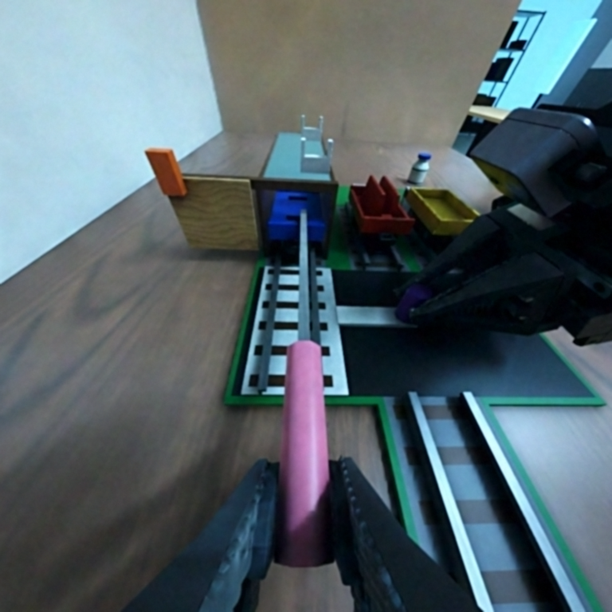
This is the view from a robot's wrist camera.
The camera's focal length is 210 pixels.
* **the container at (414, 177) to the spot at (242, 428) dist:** 54.6 centimetres.
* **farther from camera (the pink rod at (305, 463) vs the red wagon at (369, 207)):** The red wagon.
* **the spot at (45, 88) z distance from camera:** 23.3 centimetres.
